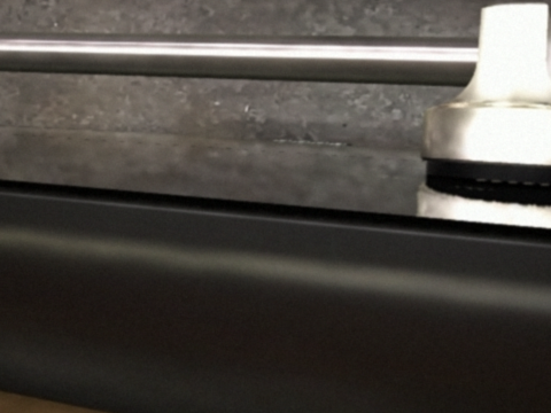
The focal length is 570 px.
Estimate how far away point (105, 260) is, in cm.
6.1
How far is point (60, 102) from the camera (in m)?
0.937
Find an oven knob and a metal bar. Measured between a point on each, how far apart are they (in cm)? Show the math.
Oven knob: pixel (524, 138), depth ≈ 9.3 cm
Metal bar: pixel (8, 47), depth ≈ 25.0 cm
Offset across the image ≈ 17.6 cm
Depth offset = 25.0 − 9.3 = 15.7 cm
Distance = √(offset across the image² + depth offset²) = √(17.6² + 15.7²) = 23.6 cm
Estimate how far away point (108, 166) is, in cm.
9.0
